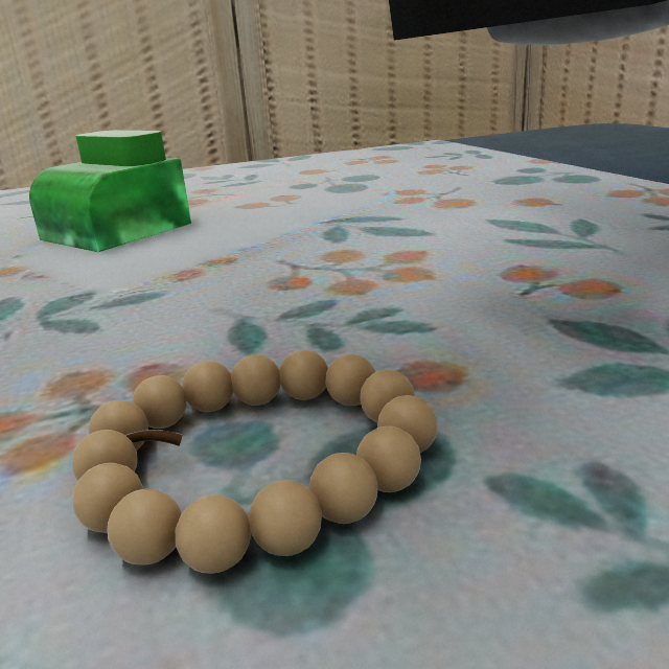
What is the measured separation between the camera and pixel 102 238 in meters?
0.341

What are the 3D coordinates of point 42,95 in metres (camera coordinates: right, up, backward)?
(-0.356, 0.291, -0.746)

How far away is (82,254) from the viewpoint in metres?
0.340

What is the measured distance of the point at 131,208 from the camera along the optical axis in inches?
13.85

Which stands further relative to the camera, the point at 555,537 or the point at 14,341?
the point at 14,341

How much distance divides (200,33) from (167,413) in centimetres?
68.6

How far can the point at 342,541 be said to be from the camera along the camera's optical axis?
0.409 feet

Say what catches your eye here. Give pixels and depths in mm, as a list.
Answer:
- green toy building block [123,210]: 348 mm
- wooden bead bracelet [106,508]: 124 mm

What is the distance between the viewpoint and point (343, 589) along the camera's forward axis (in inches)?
4.47

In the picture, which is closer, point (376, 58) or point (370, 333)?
point (370, 333)

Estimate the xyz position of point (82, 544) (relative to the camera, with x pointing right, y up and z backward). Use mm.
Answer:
(-53, -44, -129)

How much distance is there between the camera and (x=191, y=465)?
0.499ft

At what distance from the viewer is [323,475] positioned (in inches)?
4.89

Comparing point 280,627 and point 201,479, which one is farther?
point 201,479

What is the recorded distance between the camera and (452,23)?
180 mm

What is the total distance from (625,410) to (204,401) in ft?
0.370

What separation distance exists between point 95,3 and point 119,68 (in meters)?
0.071

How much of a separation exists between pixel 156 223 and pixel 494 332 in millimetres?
235
